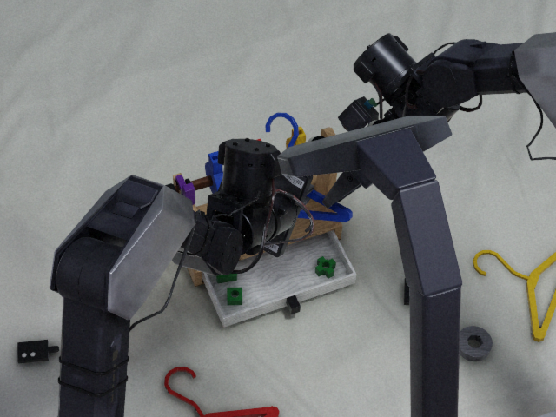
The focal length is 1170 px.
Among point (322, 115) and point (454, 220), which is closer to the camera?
point (454, 220)

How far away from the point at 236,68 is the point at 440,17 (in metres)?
0.378

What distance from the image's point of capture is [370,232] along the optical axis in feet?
5.839

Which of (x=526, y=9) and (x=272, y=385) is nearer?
(x=272, y=385)

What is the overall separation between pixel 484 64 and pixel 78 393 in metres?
0.553

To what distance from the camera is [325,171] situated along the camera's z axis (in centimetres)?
101.9

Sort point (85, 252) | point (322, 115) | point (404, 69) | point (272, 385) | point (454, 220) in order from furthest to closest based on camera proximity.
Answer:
point (322, 115)
point (454, 220)
point (272, 385)
point (404, 69)
point (85, 252)

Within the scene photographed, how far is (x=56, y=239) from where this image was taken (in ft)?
5.771

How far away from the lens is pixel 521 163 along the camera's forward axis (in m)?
1.859

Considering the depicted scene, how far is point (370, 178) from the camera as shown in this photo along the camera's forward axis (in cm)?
99.5

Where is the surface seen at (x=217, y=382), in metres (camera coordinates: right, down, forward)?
(-0.084, 0.242, 1.629)

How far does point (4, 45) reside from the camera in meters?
1.974

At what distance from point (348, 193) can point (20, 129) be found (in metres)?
0.641

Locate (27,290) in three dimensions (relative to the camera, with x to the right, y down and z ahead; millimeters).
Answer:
(-366, 120, 1708)

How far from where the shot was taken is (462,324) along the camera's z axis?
1.692 m

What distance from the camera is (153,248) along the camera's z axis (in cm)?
111.3

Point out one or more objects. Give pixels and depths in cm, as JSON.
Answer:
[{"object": "blue hanger", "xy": [346, 215], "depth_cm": 147.9}, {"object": "red hanger", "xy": [248, 413], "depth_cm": 158.8}, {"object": "ring", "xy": [466, 334], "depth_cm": 166.5}]

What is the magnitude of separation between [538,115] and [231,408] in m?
0.725
